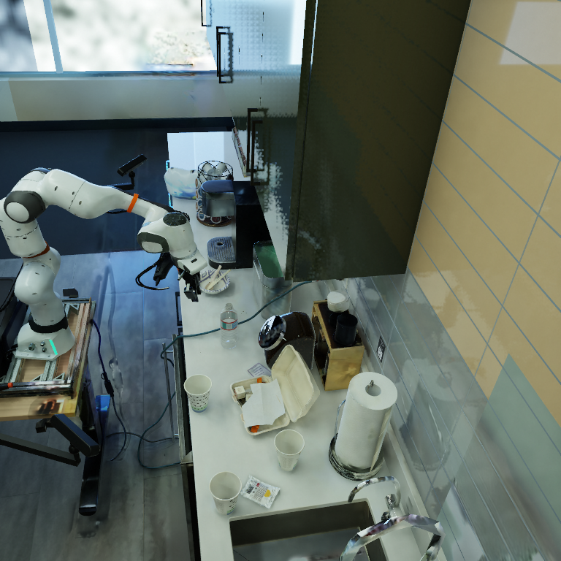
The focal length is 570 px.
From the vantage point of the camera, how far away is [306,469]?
68.33 inches

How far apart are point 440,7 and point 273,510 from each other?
1.35 meters

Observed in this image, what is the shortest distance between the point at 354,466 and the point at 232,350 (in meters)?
0.65

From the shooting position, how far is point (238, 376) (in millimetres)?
2017

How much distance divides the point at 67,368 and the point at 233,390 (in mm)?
651

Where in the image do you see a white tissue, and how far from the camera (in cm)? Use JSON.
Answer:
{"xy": [263, 407], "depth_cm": 187.1}

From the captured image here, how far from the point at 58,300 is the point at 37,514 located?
1.08 meters

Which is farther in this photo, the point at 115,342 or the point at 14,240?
the point at 115,342

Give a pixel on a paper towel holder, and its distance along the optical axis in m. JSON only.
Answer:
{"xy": [334, 460], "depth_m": 1.724}

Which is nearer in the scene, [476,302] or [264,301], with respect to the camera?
[476,302]

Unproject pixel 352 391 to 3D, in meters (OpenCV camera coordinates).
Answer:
(0.199, 0.309, 1.566)

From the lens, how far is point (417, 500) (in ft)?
5.13

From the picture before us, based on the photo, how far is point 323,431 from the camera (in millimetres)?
1851

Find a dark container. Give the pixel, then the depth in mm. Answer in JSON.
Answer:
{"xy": [304, 344], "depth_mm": 1955}

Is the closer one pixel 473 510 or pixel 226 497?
pixel 473 510

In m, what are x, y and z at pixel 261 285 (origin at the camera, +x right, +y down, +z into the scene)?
(-0.072, 0.021, 2.188)

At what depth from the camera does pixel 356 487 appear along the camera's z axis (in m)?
1.47

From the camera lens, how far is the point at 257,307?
2319 millimetres

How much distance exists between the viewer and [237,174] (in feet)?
10.55

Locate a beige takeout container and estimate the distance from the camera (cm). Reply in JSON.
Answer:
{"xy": [301, 380], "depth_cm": 190.4}

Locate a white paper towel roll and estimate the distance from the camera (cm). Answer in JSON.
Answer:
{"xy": [361, 429], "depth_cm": 158.6}

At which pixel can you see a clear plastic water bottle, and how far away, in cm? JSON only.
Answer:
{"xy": [228, 312], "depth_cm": 202.5}

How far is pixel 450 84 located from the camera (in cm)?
124.1
